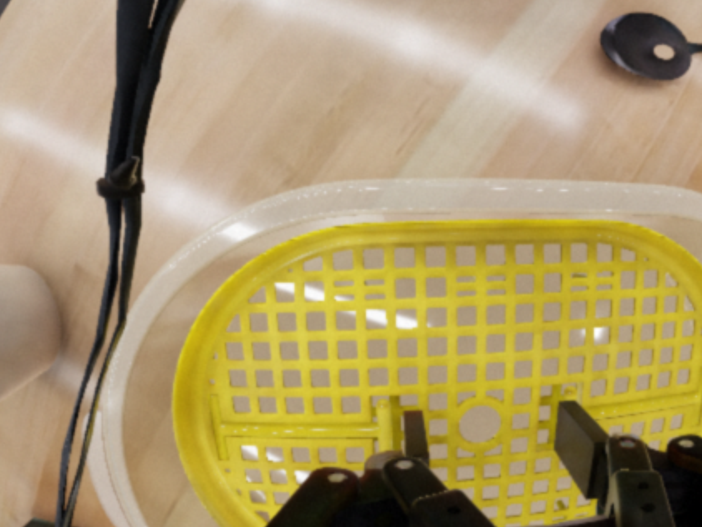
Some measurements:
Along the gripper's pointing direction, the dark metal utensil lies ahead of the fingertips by 2.0 centimeters.
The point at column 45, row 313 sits 20.5 centimeters from the gripper's fingertips.
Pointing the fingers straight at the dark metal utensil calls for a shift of 6.5 centimeters to the right and 15.6 centimeters up.
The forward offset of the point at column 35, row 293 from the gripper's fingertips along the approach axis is 0.6 centimeters.
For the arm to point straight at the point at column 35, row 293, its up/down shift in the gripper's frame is 4.9 centimeters up.
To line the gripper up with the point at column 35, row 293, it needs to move 20.4 centimeters to the left.
